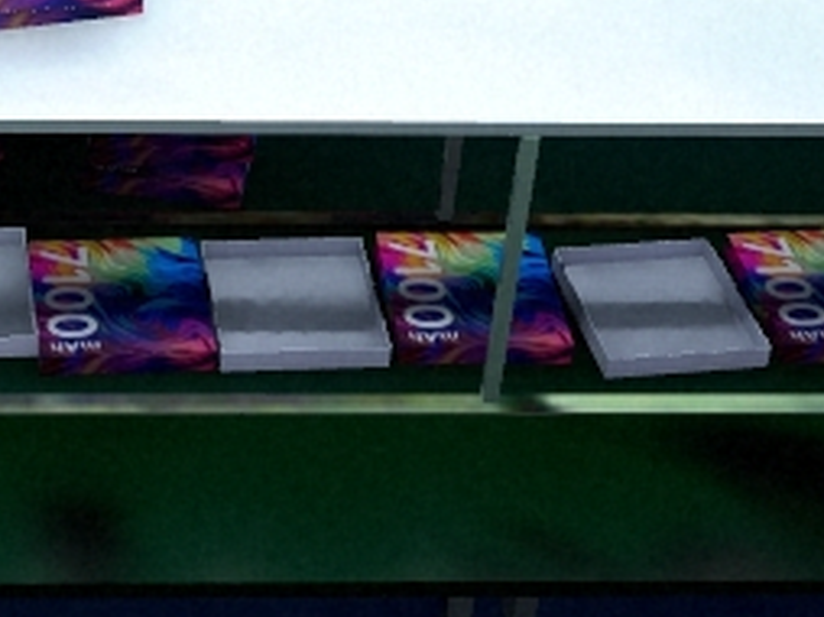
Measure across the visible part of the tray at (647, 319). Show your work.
Actual size ≈ 27.4 cm
Edge pixels: (574, 313), (745, 302)
Size in pixels = √((745 - 574)² + (313 - 302)²) = 171 px
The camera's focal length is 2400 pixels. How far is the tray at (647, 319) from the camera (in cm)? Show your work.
Distance = focal length · actual size / size in pixels = 2400 · 27.4 / 171 = 384.6 cm
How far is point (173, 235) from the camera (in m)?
3.81
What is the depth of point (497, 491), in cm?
332.6
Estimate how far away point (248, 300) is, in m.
3.68
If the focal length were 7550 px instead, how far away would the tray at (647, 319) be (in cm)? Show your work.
Distance = focal length · actual size / size in pixels = 7550 · 27.4 / 171 = 1209.8 cm
